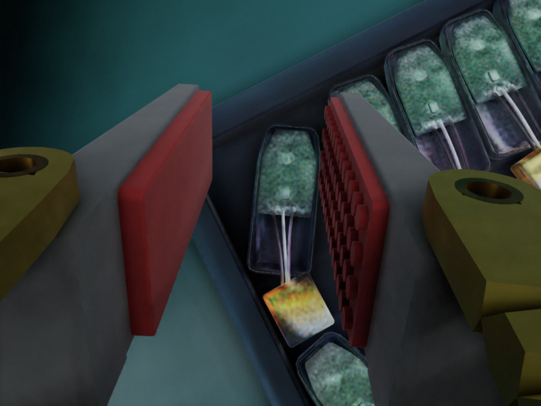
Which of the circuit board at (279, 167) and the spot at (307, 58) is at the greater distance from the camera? The spot at (307, 58) is the more distant one.
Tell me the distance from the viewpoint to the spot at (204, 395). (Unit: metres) Maybe 0.155 m.
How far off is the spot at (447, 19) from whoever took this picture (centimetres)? It's about 15.0 cm away.
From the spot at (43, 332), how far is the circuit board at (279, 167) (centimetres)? I'd say 10.4 cm.
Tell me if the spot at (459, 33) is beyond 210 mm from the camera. no
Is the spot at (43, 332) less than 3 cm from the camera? no
